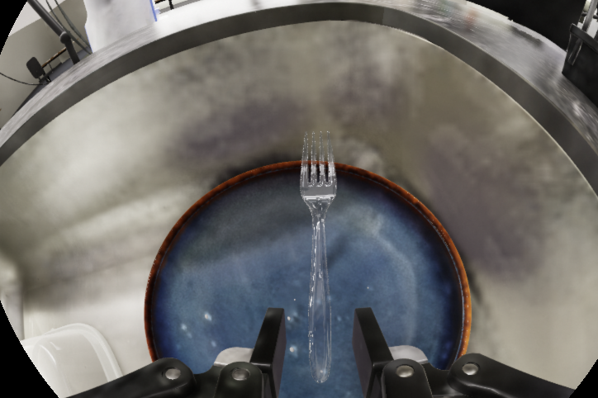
Input: how far left or right do the fingers have to go to be in line with the surface at (177, 334)
Output: For the surface at (177, 334): 93 millimeters left.
Input: Work out where to send the fingers, relative to themselves, to reach the surface at (201, 206).
Output: Go 87 millimeters left, 45 millimeters up and 72 millimeters forward.
Input: Figure out the distance from the fingertips to the clear fork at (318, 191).
Output: The fingertips are 98 millimeters from the clear fork.
Input: As seen by the hand camera, should the hand move up or down to line up on the surface at (177, 334)?
Output: Down, in its own frame.
Input: Is the surface at (206, 277) positioned less than 160 millimeters from the arm's fingertips?
Output: yes
